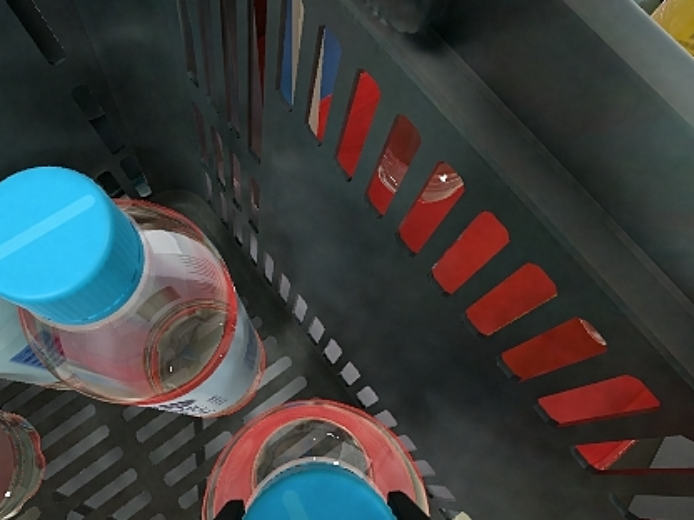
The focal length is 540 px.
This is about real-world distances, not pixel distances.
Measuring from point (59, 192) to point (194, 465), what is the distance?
0.226 meters

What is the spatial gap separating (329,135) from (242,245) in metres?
0.164

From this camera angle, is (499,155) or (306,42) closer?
(499,155)

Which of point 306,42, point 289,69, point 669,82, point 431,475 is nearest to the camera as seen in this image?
point 669,82

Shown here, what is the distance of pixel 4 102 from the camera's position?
21.4 centimetres

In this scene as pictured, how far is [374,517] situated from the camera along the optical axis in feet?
0.287

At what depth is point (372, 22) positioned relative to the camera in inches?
4.51

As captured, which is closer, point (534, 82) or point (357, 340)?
point (534, 82)

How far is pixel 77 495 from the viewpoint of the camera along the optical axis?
27.3cm

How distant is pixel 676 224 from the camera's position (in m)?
0.093

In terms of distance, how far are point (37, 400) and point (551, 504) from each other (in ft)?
0.874

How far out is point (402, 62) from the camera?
113 millimetres

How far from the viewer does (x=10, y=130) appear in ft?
0.738

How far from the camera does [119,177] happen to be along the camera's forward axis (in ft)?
0.946

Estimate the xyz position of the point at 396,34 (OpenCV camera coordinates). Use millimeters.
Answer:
(9, -44, 114)

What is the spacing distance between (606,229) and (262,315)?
0.234 m

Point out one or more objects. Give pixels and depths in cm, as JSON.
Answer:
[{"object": "blue capped bottle", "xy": [189, 327], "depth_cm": 13.7}]

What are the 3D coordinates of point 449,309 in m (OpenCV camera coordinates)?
(0.027, 0.014, 0.151)
